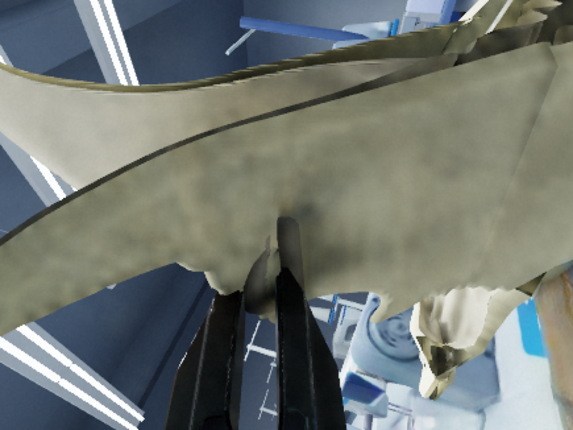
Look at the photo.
Looking through the camera, the cream cloth garment at <506, 136> is about 12 centimeters away.
The real-world distance between the point at <225, 236> and the cream cloth garment at <506, 136> is approximately 11 centimeters.
Looking through the camera, the point at <225, 236> is about 9 centimeters away.
The point at <565, 69> sits 11 centimeters from the camera.
The estimated depth of the point at <538, 230> from the camera is 17 centimeters.
The point at <480, 301> has a depth from the camera of 25 centimeters.
